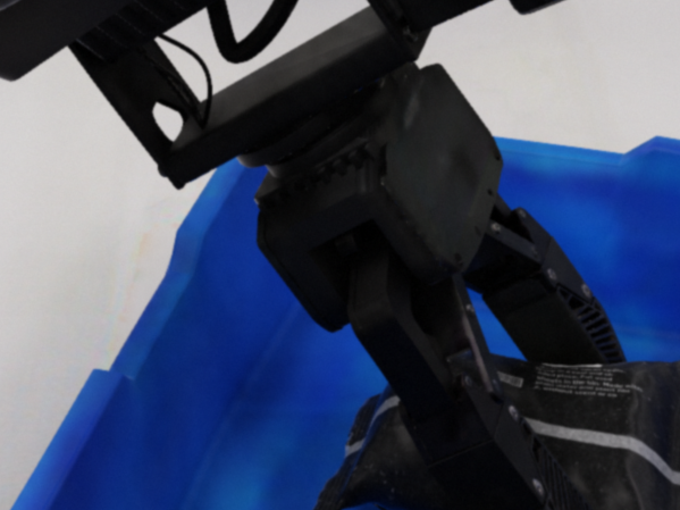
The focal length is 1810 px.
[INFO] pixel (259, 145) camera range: 22.1 inches
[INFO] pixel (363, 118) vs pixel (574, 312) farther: Pixel (574, 312)
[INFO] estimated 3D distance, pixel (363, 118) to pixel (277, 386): 7.3 inches
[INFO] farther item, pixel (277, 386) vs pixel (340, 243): Pixel (277, 386)
